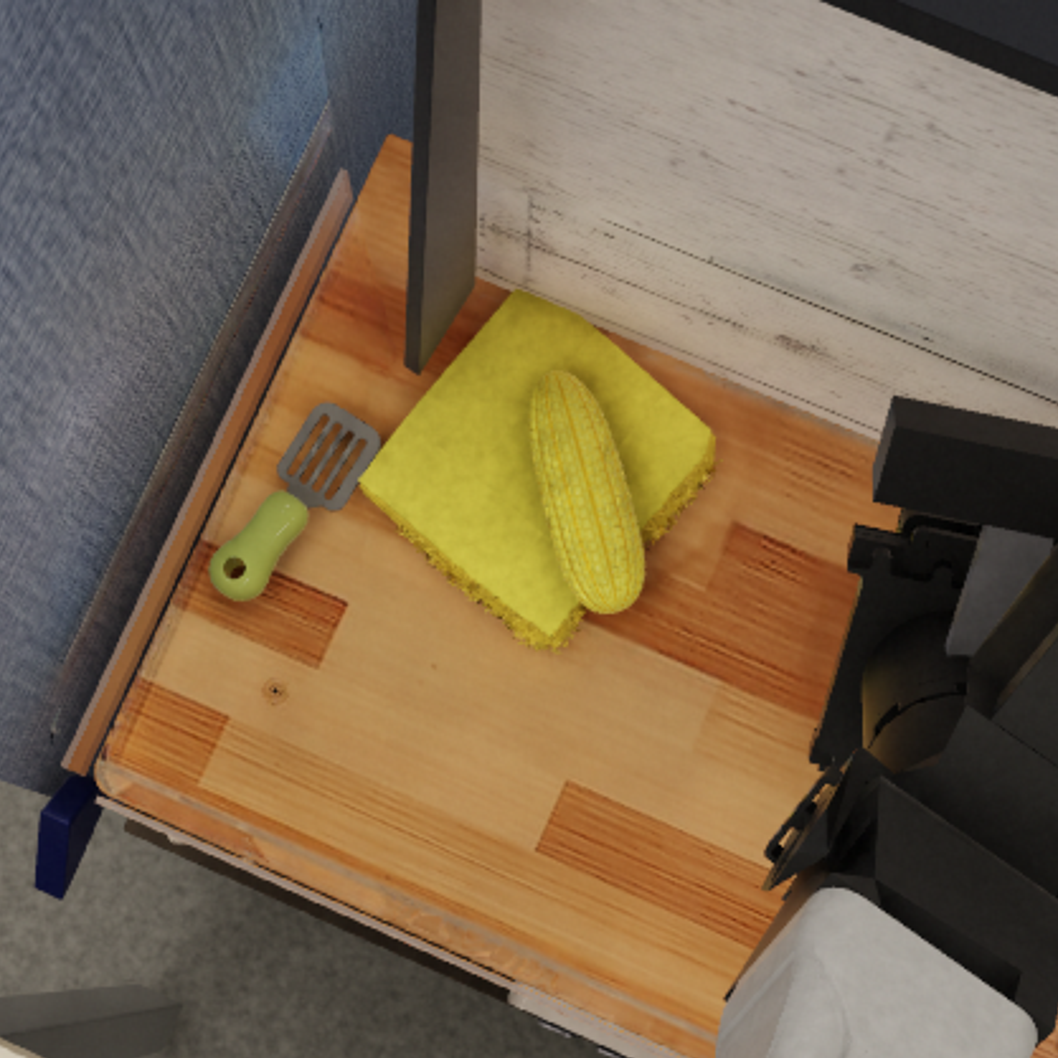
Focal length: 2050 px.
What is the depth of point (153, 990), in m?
1.710
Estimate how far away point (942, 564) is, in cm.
66.0
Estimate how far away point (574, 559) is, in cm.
78.9
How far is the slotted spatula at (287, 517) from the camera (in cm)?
82.6
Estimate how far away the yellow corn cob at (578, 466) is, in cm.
82.2
